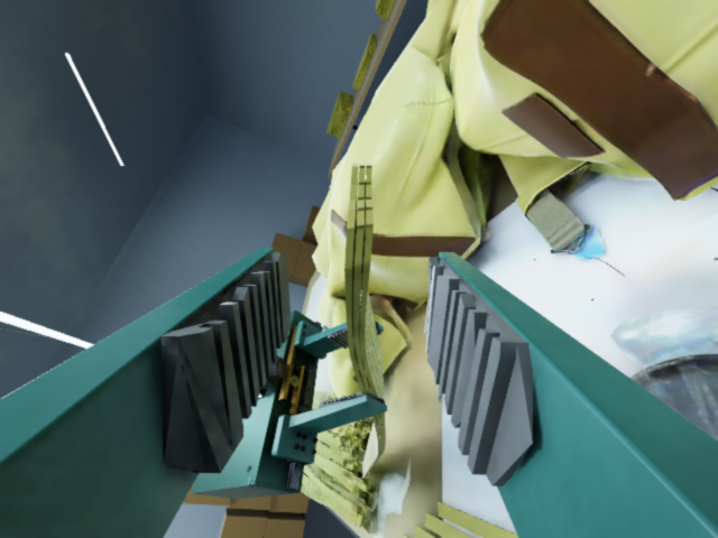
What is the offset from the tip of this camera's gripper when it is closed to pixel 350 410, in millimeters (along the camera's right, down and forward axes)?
(-5, 93, 115)

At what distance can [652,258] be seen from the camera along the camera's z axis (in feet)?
0.753

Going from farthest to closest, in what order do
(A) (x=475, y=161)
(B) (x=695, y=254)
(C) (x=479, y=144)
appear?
(A) (x=475, y=161), (C) (x=479, y=144), (B) (x=695, y=254)

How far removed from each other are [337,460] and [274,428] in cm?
50.7

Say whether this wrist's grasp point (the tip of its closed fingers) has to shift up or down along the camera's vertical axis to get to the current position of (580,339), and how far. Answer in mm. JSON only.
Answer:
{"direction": "down", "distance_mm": 60}

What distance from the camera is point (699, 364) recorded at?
14.6cm

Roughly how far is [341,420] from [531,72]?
0.250 meters

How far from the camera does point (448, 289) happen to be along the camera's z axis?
0.177 feet

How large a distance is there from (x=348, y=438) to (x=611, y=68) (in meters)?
0.681

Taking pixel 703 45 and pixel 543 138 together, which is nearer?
pixel 703 45

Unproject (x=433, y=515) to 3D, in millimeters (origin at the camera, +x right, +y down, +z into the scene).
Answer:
(100, 331, 372)

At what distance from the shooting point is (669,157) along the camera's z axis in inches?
6.74

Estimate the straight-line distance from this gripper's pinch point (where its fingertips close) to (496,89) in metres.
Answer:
0.187

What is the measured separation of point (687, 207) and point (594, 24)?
18.5 centimetres

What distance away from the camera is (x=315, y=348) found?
0.266 m

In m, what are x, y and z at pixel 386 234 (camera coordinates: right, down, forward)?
(0.036, -0.045, 0.367)

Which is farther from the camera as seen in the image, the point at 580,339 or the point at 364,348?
the point at 580,339

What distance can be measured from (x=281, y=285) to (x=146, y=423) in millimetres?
41

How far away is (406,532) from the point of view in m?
0.409

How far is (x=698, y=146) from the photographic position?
0.163 meters

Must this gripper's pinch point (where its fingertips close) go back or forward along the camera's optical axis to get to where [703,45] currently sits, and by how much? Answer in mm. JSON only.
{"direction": "forward", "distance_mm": 53}

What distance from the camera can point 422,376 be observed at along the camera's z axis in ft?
1.591

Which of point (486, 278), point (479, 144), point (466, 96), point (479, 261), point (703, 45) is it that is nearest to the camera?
point (486, 278)

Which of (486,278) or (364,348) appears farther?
(364,348)

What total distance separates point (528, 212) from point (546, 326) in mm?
348

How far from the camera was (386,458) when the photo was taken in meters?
0.514

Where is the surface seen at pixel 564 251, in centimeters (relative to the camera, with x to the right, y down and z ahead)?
(21.8, -1.8, 29.3)
